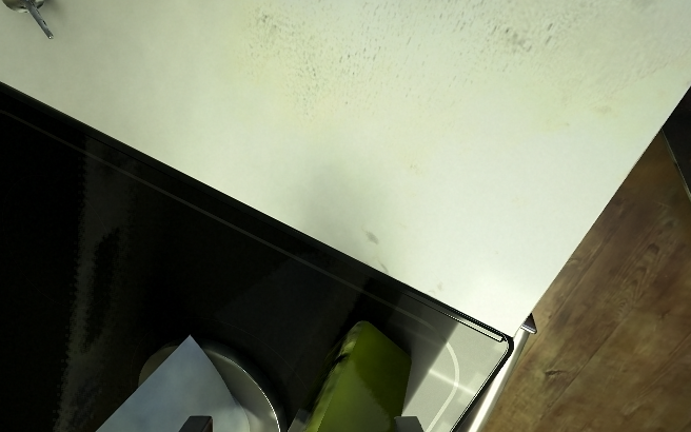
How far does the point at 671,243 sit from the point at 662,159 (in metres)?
0.224

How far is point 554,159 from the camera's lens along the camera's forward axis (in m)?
0.268

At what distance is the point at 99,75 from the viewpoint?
344 millimetres

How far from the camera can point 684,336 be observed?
1.135 metres

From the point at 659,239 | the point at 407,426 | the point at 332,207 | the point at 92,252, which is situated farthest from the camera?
the point at 659,239

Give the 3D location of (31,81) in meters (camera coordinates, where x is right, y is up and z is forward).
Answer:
(-0.291, 0.124, 0.366)

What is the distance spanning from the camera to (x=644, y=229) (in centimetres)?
109.1

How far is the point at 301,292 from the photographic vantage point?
1.149 ft

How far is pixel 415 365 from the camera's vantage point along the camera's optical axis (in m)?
0.340

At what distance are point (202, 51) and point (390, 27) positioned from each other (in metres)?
0.146

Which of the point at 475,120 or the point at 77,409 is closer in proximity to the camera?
the point at 475,120

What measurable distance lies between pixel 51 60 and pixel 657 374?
153.2cm

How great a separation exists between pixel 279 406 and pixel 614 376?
4.014 ft

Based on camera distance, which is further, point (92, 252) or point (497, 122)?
point (92, 252)

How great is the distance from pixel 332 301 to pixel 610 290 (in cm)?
110.7

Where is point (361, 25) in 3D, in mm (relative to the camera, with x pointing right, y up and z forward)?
(10, 128, 278)

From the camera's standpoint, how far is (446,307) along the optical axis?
1.044ft

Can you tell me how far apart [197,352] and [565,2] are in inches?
15.17

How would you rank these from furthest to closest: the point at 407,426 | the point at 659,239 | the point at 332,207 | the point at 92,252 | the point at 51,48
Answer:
the point at 659,239 → the point at 92,252 → the point at 51,48 → the point at 332,207 → the point at 407,426

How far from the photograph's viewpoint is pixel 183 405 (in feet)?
1.093

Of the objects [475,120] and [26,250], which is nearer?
[475,120]

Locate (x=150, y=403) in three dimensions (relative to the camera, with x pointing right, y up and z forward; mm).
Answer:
(-157, -150, 315)

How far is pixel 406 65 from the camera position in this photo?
0.277 metres
